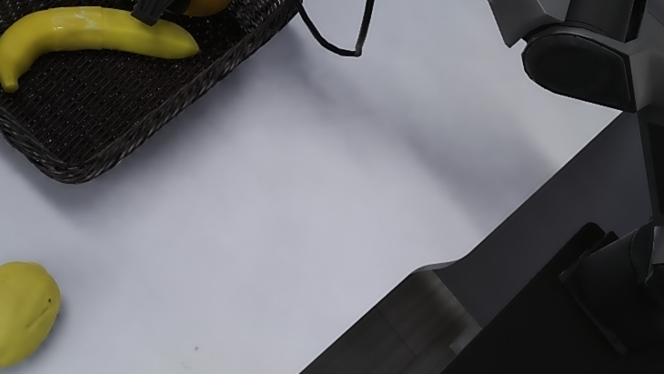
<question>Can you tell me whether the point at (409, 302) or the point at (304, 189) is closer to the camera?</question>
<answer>point at (304, 189)</answer>
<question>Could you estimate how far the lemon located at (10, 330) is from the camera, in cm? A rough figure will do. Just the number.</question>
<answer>67</answer>
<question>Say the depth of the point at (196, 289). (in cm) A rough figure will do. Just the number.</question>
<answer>78</answer>
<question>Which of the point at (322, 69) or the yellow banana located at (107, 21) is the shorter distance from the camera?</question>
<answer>yellow banana located at (107, 21)</answer>
